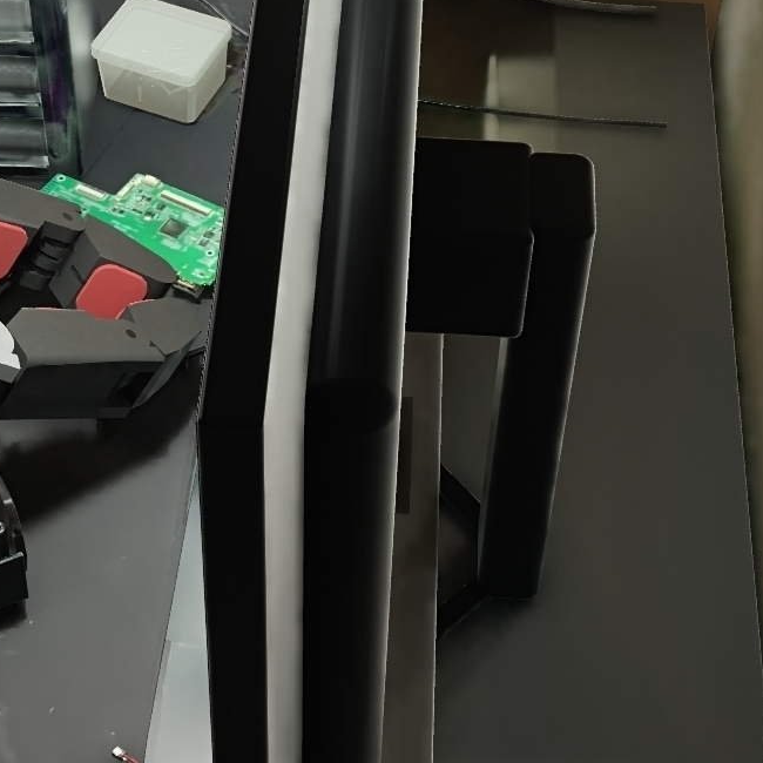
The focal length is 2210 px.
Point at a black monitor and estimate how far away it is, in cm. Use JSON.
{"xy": [309, 427], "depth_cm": 67.1}
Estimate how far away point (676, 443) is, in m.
1.131
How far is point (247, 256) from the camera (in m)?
0.504
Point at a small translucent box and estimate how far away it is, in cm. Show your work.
Location: (183, 67)
Endpoints: (95, 38), (225, 77)
Size in the image = sqrt((225 - 95)**2 + (77 - 38)**2) = 136 px
Physical size ~ 8.3 cm
Distance = focal length * physical size / size in the image = 2210 * 8.3 / 136 = 134.9 cm
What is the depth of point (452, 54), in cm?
133.6
